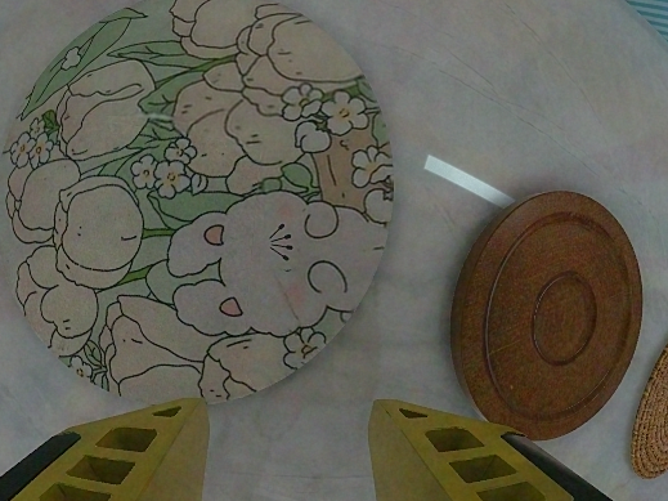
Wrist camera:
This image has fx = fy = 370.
Closer to the TCP: the brown woven coaster at (662, 423) or the green patterned round coaster at (211, 188)?
The green patterned round coaster.
Forward distance along the gripper's axis, fingertips to the spot at pixel (612, 430)?
16 millimeters.
Please report the distance between the lens and the dark brown wooden coaster at (574, 325).
127 millimeters.
the depth at the spot at pixel (348, 341)?
136 millimeters.
Find the left/right offset of the dark brown wooden coaster at (574, 325) relative to the tips of the gripper.
125 millimeters to the right.
Work out how far left or right the spot at pixel (434, 379) is from the claw.
59 millimeters to the right.
vertical distance from gripper axis to the dark brown wooden coaster at (574, 325) (gripper frame)?
1 millimeter up.
